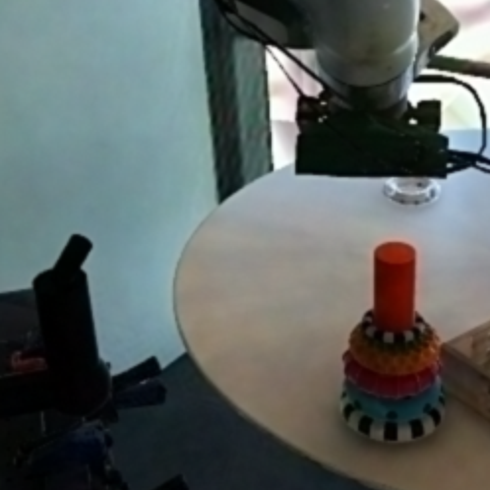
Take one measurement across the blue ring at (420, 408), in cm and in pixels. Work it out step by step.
True size ≈ 8.8 cm
Opposite edges: (348, 400), (438, 398)
Size in the image = √((438 − 348)² + (400 − 398)²) = 90 px
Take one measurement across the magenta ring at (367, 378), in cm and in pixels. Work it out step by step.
True size ≈ 8.7 cm
Opposite edges: (344, 369), (434, 379)
Size in the image = √((434 − 344)² + (379 − 369)²) = 91 px
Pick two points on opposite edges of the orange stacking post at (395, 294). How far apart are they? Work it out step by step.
True size ≈ 8.7 cm
Opposite edges: (395, 242), (395, 332)
Size in the image = 332 − 242 = 90 px
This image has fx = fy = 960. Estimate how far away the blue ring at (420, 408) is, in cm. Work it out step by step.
Depth = focal length × true size ÷ size in the image = 960 × 8.8 ÷ 90 = 93.9 cm
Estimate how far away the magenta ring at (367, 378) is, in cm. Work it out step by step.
Depth = focal length × true size ÷ size in the image = 960 × 8.7 ÷ 91 = 91.8 cm
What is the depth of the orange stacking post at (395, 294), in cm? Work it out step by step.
Depth = focal length × true size ÷ size in the image = 960 × 8.7 ÷ 90 = 92.8 cm
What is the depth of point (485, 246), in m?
1.275
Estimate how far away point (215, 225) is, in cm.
137.5
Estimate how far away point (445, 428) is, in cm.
96.2
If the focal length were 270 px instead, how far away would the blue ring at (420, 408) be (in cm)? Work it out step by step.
Depth = focal length × true size ÷ size in the image = 270 × 8.8 ÷ 90 = 26.4 cm
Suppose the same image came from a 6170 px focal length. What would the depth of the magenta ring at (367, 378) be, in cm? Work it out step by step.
Depth = focal length × true size ÷ size in the image = 6170 × 8.7 ÷ 91 = 589.9 cm
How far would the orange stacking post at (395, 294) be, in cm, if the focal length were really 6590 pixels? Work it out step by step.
Depth = focal length × true size ÷ size in the image = 6590 × 8.7 ÷ 90 = 637.0 cm
